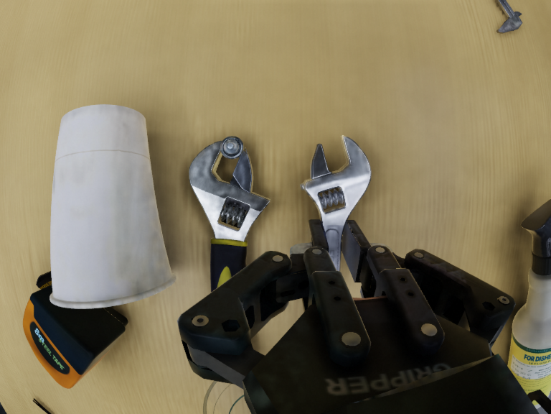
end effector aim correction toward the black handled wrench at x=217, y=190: 72 millimeters left and 24 millimeters up.
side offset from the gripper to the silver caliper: 219 millimeters right.
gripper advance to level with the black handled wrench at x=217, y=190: 12 millimeters.
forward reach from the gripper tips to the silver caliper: 75 millimeters.
